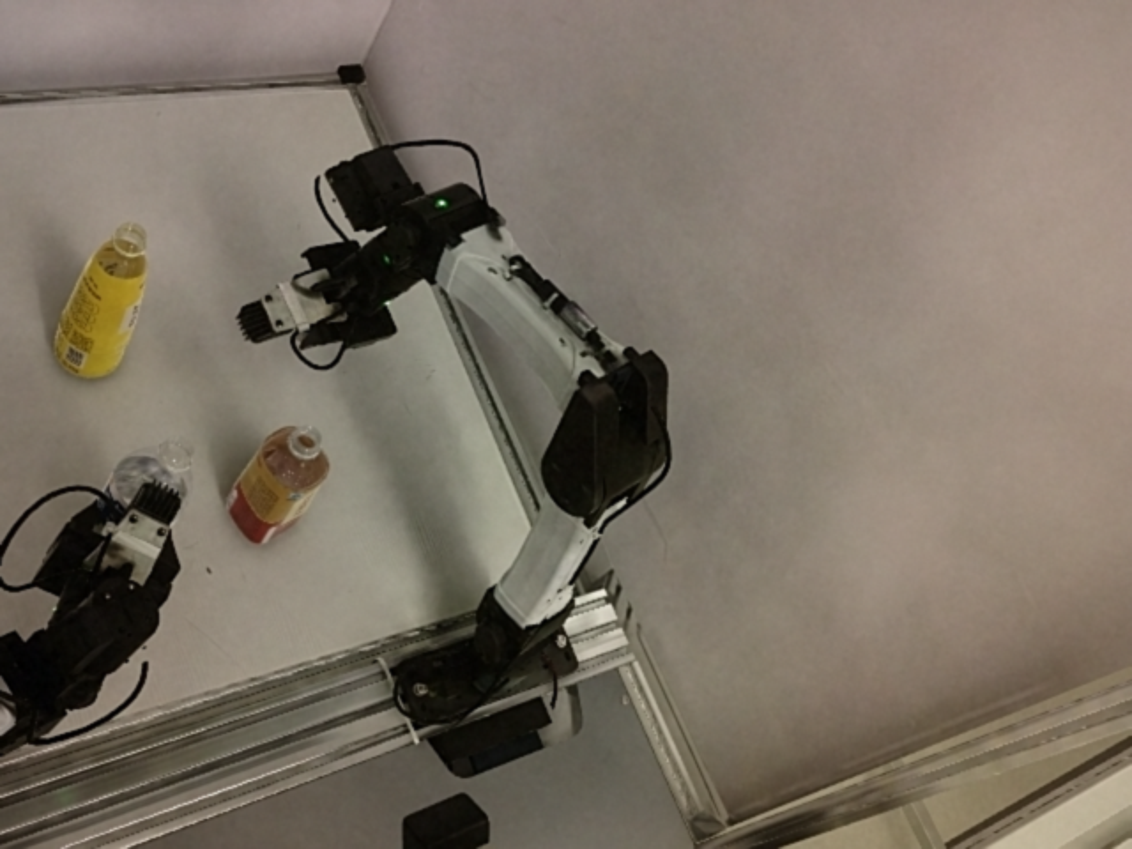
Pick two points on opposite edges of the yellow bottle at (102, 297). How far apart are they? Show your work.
True size ≈ 6.4 cm
Endpoints: (74, 288), (139, 310)
Size in pixels = √((139 − 74)² + (310 − 288)²) = 69 px
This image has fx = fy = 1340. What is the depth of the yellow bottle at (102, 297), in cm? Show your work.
Depth = focal length × true size ÷ size in pixels = 1340 × 6.4 ÷ 69 = 124.3 cm
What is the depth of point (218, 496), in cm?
140.1
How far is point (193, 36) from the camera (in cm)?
157.6
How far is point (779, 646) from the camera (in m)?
1.332
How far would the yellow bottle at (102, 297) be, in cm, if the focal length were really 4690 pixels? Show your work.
Depth = focal length × true size ÷ size in pixels = 4690 × 6.4 ÷ 69 = 435.0 cm
